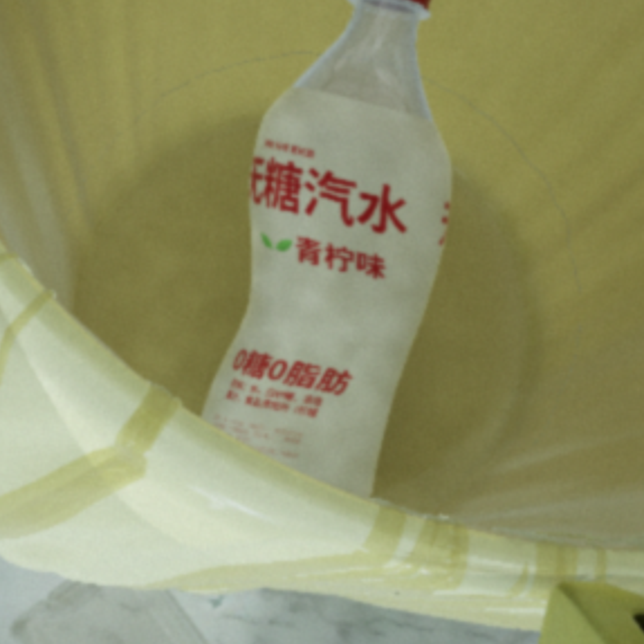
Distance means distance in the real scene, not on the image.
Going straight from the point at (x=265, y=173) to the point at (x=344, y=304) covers 5.6 cm.
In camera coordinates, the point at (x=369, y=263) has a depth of 37.4 cm.
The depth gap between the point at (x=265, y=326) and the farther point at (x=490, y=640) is 6.2 cm.
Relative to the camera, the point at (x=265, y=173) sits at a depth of 36.9 cm.
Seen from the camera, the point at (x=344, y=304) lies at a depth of 37.1 cm.
